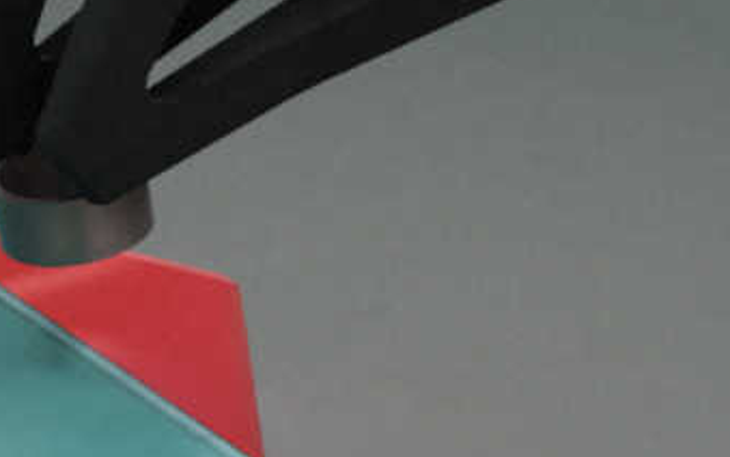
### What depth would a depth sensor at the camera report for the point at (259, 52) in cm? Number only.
49.1

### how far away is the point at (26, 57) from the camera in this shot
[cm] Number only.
50.0

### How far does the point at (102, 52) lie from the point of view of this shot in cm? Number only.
47.7

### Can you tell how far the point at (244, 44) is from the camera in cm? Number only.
49.4

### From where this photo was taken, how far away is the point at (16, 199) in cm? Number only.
49.1

